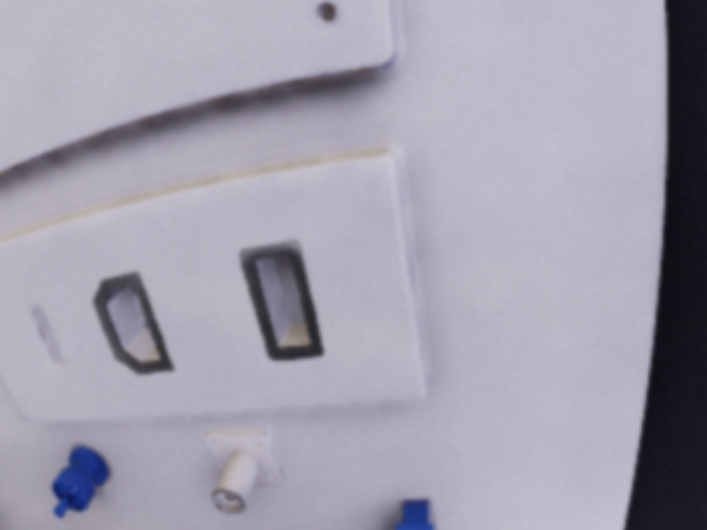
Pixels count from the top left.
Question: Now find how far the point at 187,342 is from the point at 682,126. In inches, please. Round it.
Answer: About 4 inches apart.

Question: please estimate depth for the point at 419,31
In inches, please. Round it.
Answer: The point at 419,31 sits about 3 inches away.

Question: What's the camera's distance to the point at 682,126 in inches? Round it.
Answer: Looks like 3 inches.

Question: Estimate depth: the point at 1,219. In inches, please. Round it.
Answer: Depth: 5 inches.

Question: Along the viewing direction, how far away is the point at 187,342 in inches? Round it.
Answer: Depth: 4 inches.

